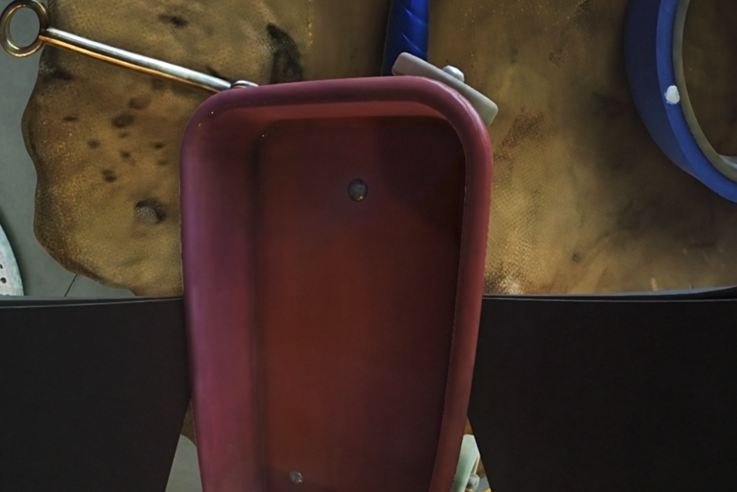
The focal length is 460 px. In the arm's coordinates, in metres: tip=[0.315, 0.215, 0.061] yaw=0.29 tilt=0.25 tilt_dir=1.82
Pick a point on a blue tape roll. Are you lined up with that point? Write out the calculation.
Blue tape roll: pixel (667, 106)
Going straight down, the gripper lands at: (315, 240)
Error right in the image ≈ 0.104 m
Error up in the image ≈ 0.044 m
Image right, in the arm's axes = (cos(yaw), sin(yaw)) = (cos(0.29), sin(0.29)) = (0.958, 0.286)
Image up, in the arm's axes = (-sin(yaw), cos(yaw)) = (-0.286, 0.958)
Move = error right × image right + error up × image up = 0.104 × (0.958, 0.286) + 0.044 × (-0.286, 0.958) = (0.087, 0.072) m
Target = tip + move = (0.315, 0.215) + (0.087, 0.072) = (0.402, 0.287) m
Length of the move = √(0.087² + 0.072²) = 0.113 m
Lined up (within 0.02 m)? 0.113 ≥ 0.02, so no
